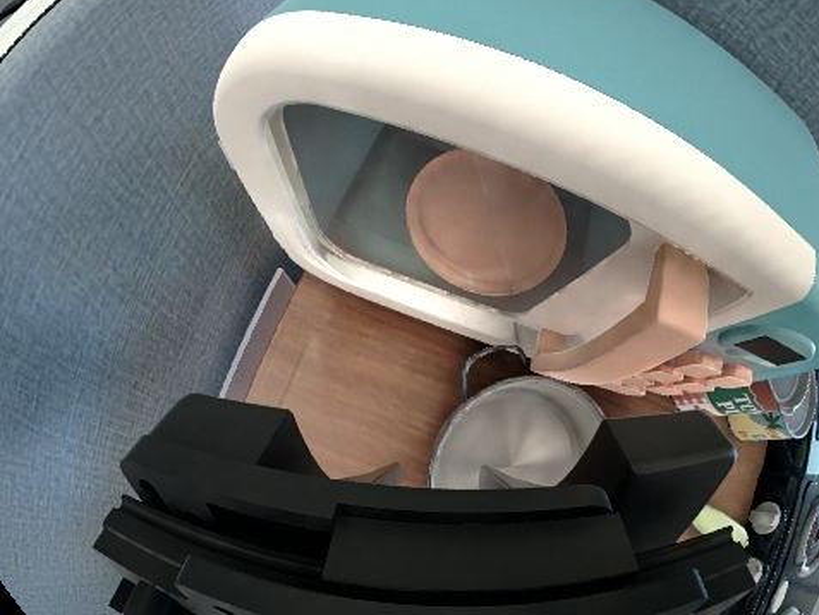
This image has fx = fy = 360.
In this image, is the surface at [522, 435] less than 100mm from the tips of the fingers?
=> yep
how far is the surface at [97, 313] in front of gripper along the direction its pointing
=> around 0.8cm
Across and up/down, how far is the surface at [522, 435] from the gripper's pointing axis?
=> right 4.4cm; down 1.9cm
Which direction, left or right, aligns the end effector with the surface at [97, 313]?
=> left
